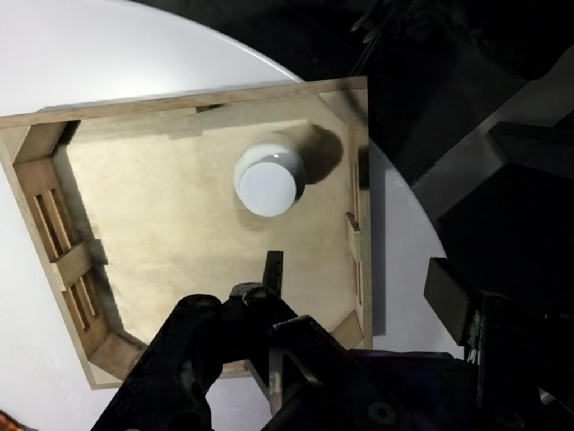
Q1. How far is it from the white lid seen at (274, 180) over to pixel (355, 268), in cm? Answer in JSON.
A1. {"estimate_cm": 16.8}

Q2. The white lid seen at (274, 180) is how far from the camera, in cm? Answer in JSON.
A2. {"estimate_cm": 23.3}

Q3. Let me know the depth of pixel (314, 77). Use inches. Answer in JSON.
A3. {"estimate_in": 51.6}

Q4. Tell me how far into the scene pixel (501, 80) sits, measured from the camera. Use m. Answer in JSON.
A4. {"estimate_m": 1.332}

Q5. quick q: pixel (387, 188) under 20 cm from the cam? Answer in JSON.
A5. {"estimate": false}

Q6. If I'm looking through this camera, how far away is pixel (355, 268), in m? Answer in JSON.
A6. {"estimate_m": 0.358}

